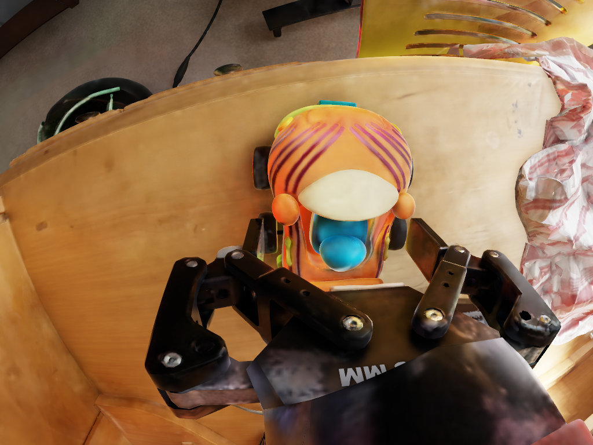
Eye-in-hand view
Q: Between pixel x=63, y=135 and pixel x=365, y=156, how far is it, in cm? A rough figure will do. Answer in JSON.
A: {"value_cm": 27}
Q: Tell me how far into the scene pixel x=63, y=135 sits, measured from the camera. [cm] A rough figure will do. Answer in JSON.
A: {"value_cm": 20}
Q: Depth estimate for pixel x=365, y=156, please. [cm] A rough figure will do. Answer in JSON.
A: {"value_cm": 13}
